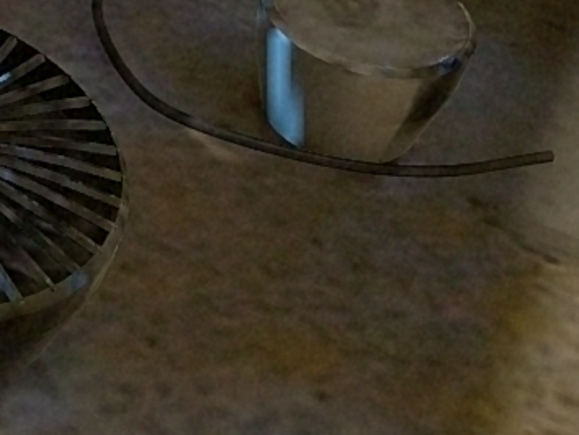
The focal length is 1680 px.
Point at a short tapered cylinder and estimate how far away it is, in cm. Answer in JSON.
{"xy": [370, 64], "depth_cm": 87.1}
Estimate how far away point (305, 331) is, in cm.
80.1
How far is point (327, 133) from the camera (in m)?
0.90
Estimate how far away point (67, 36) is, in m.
0.97
